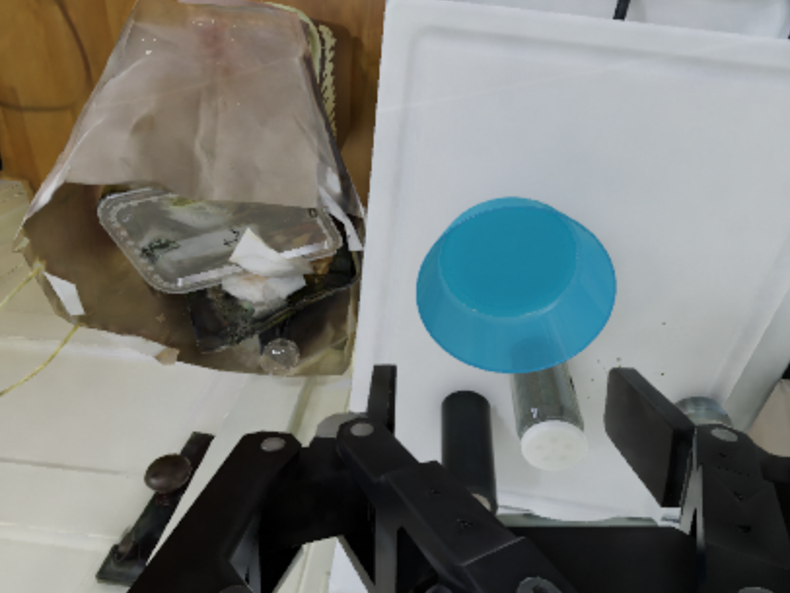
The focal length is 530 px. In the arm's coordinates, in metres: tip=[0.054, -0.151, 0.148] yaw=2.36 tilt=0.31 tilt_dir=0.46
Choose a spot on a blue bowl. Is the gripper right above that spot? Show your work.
Blue bowl: at (502, 271)
Where the gripper would land: (477, 179)
Gap right in the picture: about 0.023 m
Gap up in the picture: about -0.066 m
Picture right, in the arm's axes = (cos(yaw), sin(yaw)) = (cos(2.36), sin(2.36)) = (-0.710, 0.704)
Picture up, in the arm's axes = (-sin(yaw), cos(yaw)) = (-0.704, -0.710)
Move = gap right * picture right + gap up * picture up = 0.023 * (-0.710, 0.704) + (-0.066) * (-0.704, -0.710) = (0.030, 0.063) m
Target = tip + move = (0.054, -0.151) + (0.030, 0.063) = (0.084, -0.088) m
Length of the move = sqrt(0.030^2 + 0.063^2) = 0.070 m
Lined up (within 0.02 m)? 0.070 >= 0.02, so no
